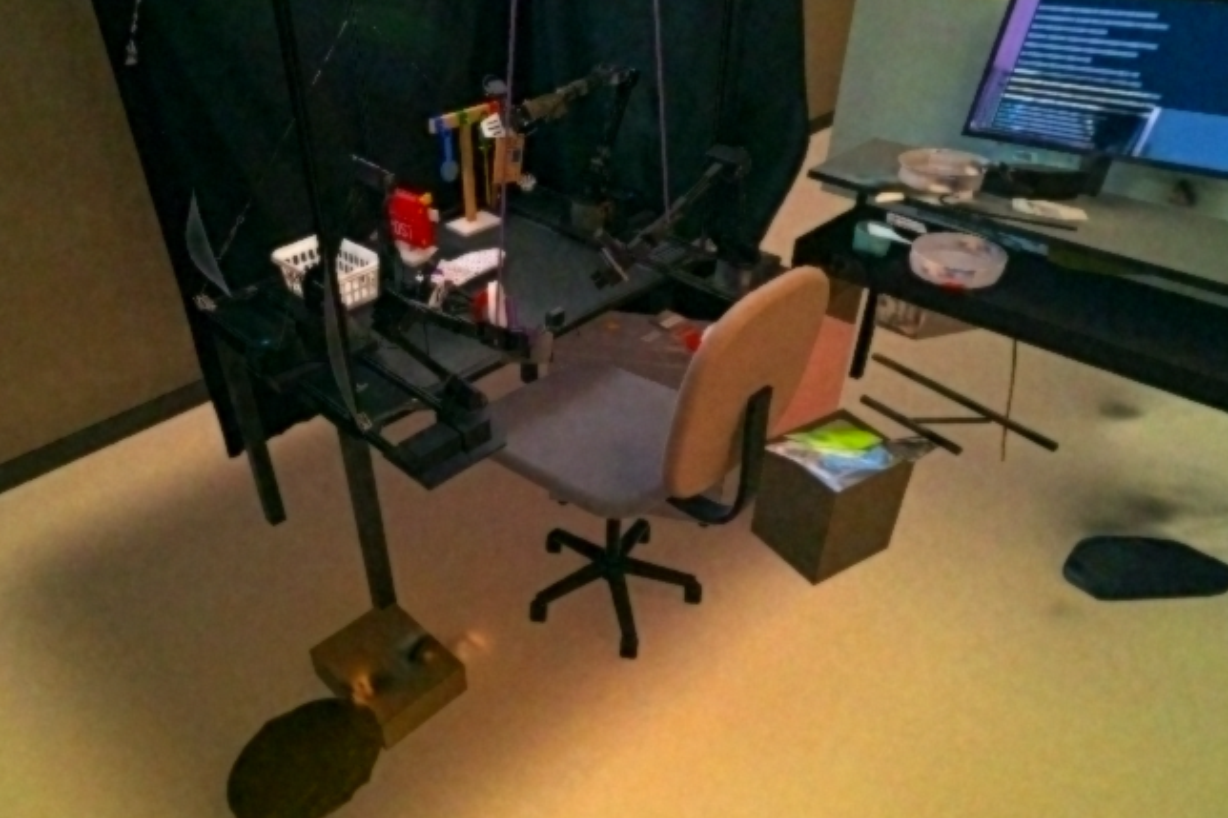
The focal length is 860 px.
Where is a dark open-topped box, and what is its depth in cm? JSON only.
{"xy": [782, 502], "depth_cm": 245.8}
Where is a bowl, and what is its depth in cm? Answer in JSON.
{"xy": [965, 172], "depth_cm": 231.6}
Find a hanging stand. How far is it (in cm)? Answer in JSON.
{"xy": [471, 220], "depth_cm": 266.7}
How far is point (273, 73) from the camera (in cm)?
215.3
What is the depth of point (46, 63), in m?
2.455
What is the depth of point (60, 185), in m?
2.616
